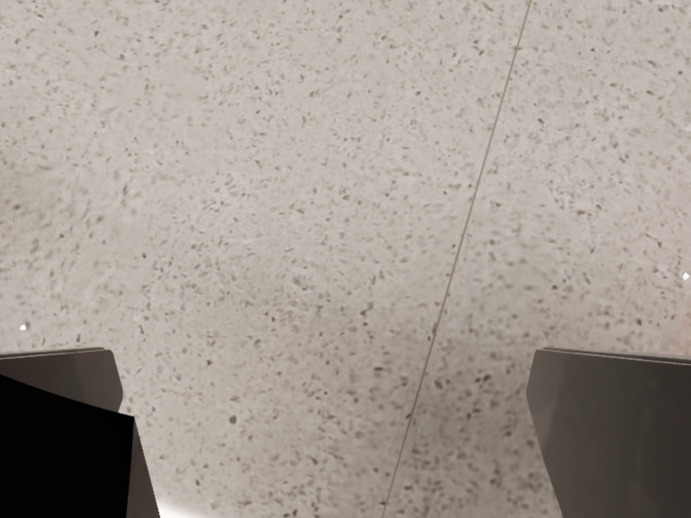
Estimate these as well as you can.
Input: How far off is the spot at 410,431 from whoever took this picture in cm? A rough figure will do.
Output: 25 cm.
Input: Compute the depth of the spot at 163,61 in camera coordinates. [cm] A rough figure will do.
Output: 28 cm.
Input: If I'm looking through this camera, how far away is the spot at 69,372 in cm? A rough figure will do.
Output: 11 cm.
